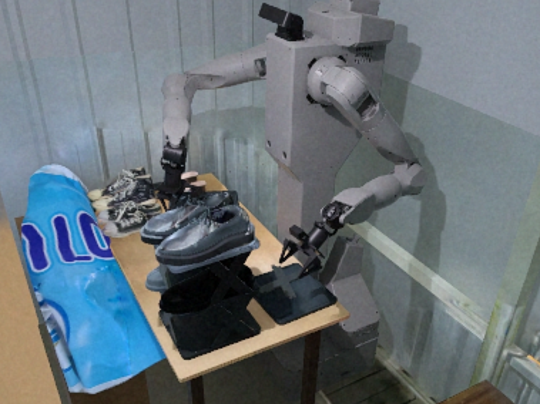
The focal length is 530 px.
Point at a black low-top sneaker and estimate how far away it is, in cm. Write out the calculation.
Position in the image: (111, 212)
Edge pixels: (97, 218), (160, 204)
Size in pixels = √((160 - 97)² + (218 - 204)²) = 65 px
Physical size ≈ 26.6 cm
Distance = focal length × physical size / size in pixels = 530 × 26.6 / 65 = 216.9 cm
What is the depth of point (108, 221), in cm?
218.4
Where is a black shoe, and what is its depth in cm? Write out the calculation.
Position in the image: (197, 290)
Edge pixels: (184, 280), (199, 311)
Size in pixels = √((199 - 184)² + (311 - 280)²) = 34 px
Physical size ≈ 10.1 cm
Distance = focal length × physical size / size in pixels = 530 × 10.1 / 34 = 157.4 cm
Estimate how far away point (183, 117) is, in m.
1.88
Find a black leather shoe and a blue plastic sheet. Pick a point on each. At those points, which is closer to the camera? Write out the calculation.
Black leather shoe: at (191, 249), depth ≈ 142.4 cm
Blue plastic sheet: at (86, 275), depth ≈ 193.2 cm
Compare the depths: 142.4 < 193.2
Answer: black leather shoe
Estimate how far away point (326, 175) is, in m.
2.01
